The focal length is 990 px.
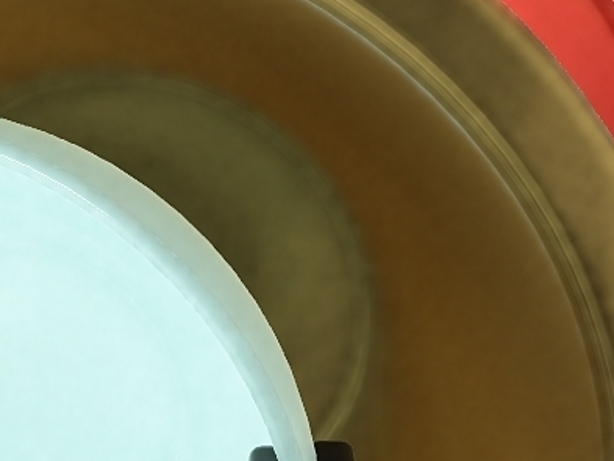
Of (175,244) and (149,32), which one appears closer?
(175,244)

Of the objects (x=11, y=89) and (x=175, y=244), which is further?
(x=11, y=89)

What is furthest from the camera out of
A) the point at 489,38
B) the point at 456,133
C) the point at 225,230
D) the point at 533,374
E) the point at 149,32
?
the point at 225,230

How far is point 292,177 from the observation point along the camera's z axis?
213mm

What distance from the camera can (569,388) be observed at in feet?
0.500

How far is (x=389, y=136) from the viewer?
7.26 inches

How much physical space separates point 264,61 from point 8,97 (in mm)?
58

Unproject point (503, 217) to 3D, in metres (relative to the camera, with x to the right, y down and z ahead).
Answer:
(0.030, -0.002, 0.155)

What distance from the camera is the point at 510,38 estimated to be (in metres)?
0.120

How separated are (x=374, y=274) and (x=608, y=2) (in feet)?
0.300

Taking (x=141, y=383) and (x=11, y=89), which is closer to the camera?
(x=141, y=383)

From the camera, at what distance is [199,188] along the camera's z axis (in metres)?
0.214

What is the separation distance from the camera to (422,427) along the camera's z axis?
8.25 inches

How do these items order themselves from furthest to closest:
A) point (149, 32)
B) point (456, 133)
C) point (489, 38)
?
point (149, 32) > point (456, 133) > point (489, 38)

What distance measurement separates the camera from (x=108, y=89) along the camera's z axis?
0.685 ft

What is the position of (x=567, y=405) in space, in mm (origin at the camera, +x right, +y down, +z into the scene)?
(40, 27, 155)

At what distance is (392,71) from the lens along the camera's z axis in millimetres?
150

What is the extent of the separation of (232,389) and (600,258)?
71mm

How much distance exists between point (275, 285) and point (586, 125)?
10.9 cm

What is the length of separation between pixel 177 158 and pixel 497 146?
0.337ft

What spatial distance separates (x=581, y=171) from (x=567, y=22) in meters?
0.037

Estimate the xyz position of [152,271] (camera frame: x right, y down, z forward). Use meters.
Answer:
(-0.027, 0.007, 0.170)

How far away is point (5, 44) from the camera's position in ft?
0.642
